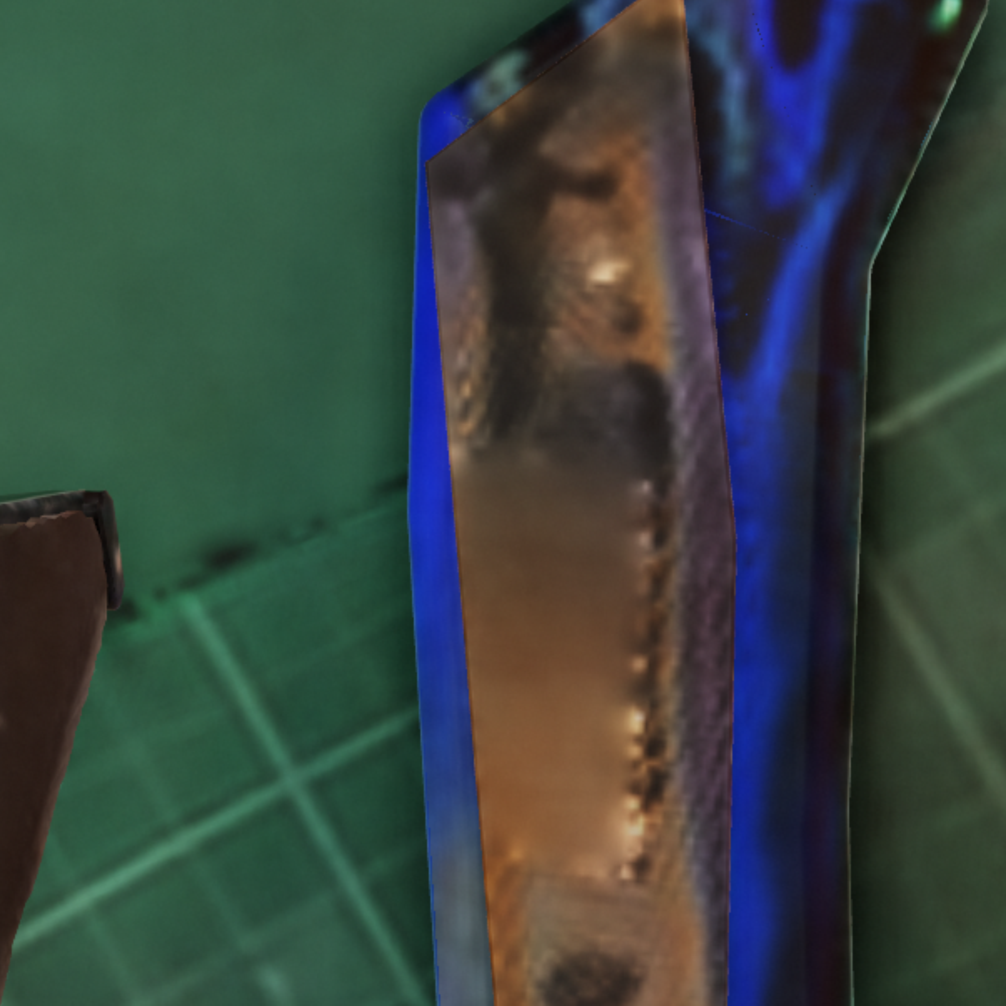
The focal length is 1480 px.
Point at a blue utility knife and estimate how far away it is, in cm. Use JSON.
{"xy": [724, 329], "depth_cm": 10.9}
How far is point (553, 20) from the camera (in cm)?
11.2
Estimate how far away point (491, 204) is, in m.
0.11
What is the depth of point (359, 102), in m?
0.12
